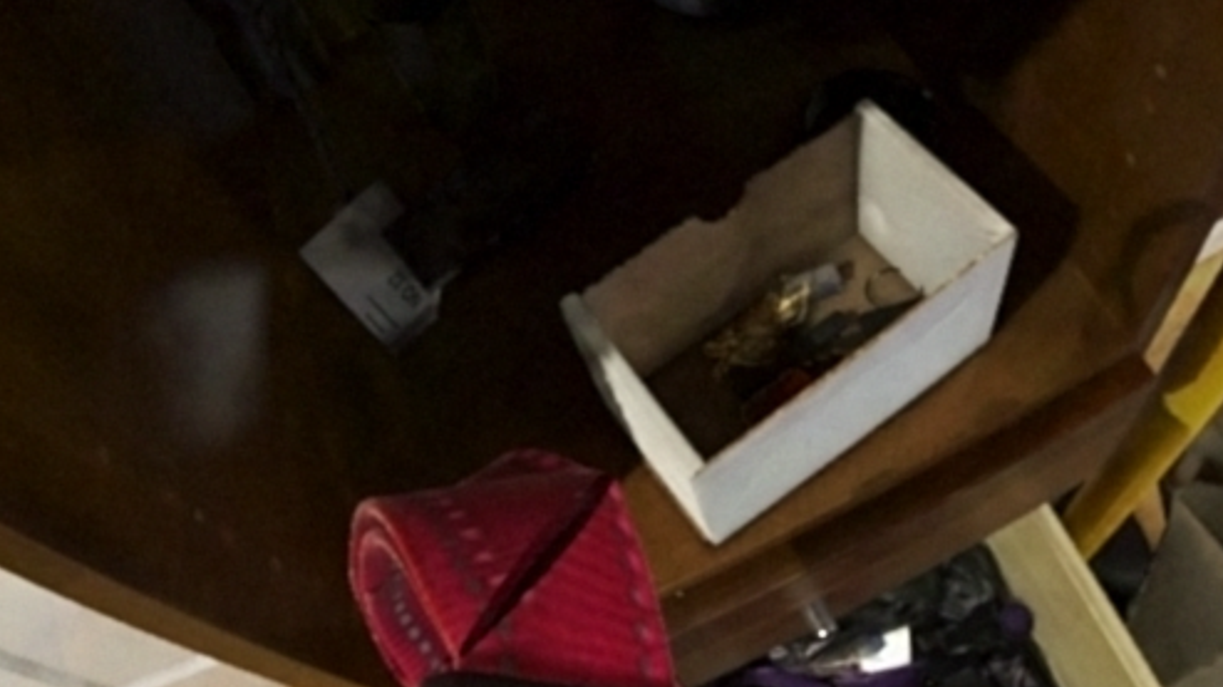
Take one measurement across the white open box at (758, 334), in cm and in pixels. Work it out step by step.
Real size ≈ 15.0 cm
Edge pixels: (625, 432), (964, 185)
Apparent size = sqrt((964 - 625)^2 + (432 - 185)^2) = 419 px
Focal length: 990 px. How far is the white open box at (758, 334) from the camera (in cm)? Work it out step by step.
Distance = focal length * real size / apparent size = 990 * 15.0 / 419 = 35.4 cm
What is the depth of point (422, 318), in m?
0.442
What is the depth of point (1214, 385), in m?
0.725
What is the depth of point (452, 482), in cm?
40.1
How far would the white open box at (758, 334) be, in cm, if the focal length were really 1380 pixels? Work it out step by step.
Distance = focal length * real size / apparent size = 1380 * 15.0 / 419 = 49.4 cm
